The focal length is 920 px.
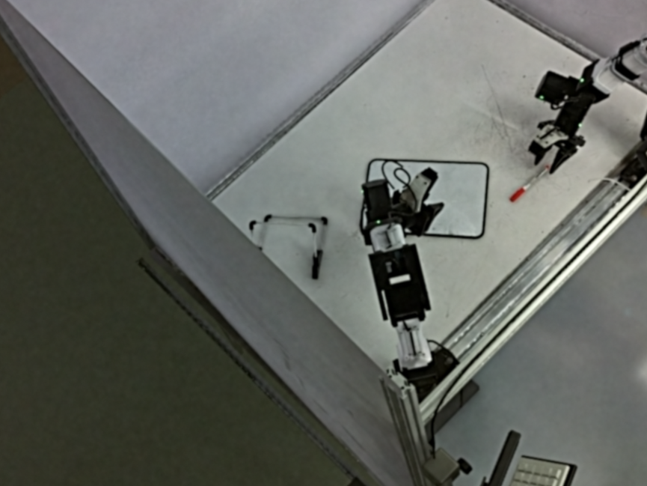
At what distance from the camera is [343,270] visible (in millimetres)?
2210

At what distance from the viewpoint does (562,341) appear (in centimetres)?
202.9

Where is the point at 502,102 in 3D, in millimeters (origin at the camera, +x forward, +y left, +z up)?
(2365, -457, 358)

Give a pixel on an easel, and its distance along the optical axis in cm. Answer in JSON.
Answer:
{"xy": [316, 276], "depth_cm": 219.4}

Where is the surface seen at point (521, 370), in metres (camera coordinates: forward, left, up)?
(2.014, -0.430, -0.276)

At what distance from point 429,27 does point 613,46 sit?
0.484m

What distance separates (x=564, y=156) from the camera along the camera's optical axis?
7.025 feet

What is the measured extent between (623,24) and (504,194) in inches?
20.16

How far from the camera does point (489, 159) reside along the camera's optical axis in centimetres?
229.2

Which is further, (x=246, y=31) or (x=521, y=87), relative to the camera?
(x=521, y=87)

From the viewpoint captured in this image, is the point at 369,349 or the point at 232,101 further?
the point at 232,101

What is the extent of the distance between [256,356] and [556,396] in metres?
0.688

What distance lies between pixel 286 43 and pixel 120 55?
507 millimetres

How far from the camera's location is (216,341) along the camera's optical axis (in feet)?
7.238

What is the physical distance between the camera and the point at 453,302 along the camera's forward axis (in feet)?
6.978

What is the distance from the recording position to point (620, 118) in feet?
7.505

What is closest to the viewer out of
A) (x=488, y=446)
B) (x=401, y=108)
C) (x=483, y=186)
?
(x=488, y=446)

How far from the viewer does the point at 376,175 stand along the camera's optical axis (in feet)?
7.599
